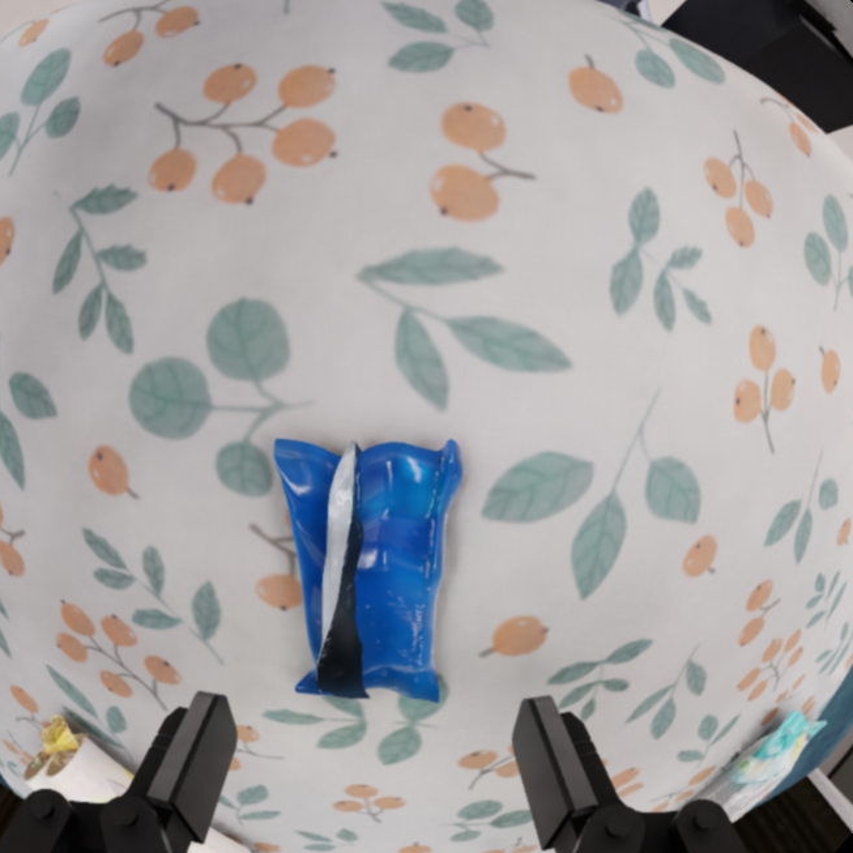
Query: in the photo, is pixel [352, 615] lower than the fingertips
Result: No.
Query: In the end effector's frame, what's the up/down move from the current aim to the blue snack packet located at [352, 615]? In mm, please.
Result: Up: 5 mm.
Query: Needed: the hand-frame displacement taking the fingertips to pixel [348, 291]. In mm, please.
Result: Left: 9 mm, up: 111 mm, forward: 68 mm.
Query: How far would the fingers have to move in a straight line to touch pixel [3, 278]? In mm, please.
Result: ~228 mm.
